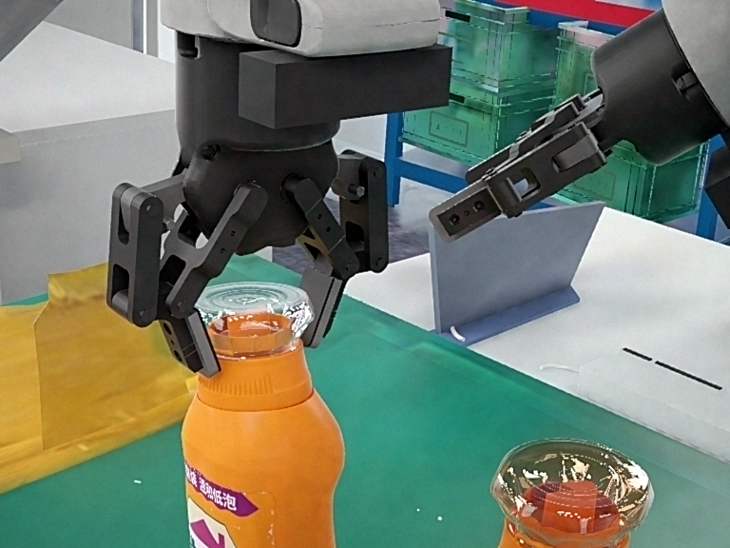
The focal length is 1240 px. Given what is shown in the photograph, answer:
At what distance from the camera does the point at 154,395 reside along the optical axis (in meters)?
1.123

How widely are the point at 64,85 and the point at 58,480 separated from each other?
1.483 m

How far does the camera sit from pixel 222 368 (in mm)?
585

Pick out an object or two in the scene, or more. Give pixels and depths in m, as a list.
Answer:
- flat white box (704, 418): 1.150 m

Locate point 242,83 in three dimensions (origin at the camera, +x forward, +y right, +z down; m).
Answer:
(0.487, -0.048, -0.075)

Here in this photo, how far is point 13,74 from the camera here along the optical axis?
2410 mm

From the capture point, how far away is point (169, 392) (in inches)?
44.67

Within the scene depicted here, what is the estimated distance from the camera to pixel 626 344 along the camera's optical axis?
1369 mm

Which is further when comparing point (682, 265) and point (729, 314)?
point (682, 265)

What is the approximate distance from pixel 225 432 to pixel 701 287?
1.080m

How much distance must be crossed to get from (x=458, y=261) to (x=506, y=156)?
0.558 metres

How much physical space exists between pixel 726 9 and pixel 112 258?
329 mm

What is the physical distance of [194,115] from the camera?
0.536m

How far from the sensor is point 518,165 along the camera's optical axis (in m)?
0.647

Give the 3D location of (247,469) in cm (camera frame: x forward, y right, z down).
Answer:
(58.2, -5.5, 9.2)

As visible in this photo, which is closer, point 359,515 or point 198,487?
point 198,487

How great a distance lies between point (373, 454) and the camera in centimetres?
107.5
